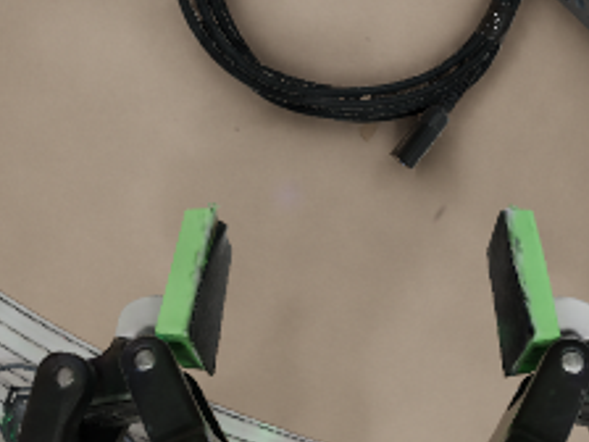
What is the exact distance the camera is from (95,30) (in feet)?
0.70

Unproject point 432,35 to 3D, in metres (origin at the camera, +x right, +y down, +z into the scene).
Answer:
(0.065, -0.088, 0.217)

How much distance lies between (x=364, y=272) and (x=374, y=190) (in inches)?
1.83

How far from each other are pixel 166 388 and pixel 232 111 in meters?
0.16

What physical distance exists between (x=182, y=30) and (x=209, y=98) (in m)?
0.04

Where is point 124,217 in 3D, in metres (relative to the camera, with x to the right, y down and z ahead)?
(-0.088, 0.000, 0.249)

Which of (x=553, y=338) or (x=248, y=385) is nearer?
(x=553, y=338)

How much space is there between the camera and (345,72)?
22.4cm

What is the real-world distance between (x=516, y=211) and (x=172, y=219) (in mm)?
179

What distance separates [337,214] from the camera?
0.25m

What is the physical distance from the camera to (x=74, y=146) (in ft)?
0.77

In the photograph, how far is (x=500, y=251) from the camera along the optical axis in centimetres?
11.6

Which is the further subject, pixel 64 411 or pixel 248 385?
pixel 248 385

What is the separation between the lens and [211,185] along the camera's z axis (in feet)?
0.80

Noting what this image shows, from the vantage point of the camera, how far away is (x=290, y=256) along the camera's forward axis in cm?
25.9

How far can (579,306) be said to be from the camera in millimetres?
100

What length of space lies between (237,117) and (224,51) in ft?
0.13

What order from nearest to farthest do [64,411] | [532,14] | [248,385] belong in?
[64,411] < [532,14] < [248,385]

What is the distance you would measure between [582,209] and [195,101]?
22.3 centimetres

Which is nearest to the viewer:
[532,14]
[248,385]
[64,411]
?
[64,411]

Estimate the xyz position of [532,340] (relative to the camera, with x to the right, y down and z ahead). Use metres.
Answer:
(0.049, 0.027, 0.095)

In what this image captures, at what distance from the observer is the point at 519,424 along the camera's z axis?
82 mm
